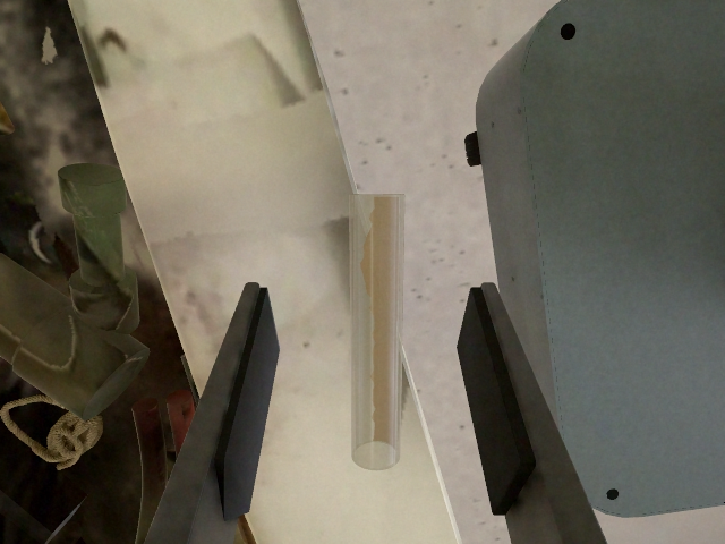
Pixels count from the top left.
In this image, the depth of the clear plastic tube at column 372, row 401 is roughly 148 mm.
The distance from the camera to the surface at column 684, row 328 is 382 mm.
The distance between the lens and the surface at column 80, row 175 is 170 mm.
Checking the surface at column 655, row 64 against the surface at column 223, row 220, the one with less depth is the surface at column 223, row 220.
The surface at column 87, row 328 sits 196 mm from the camera.
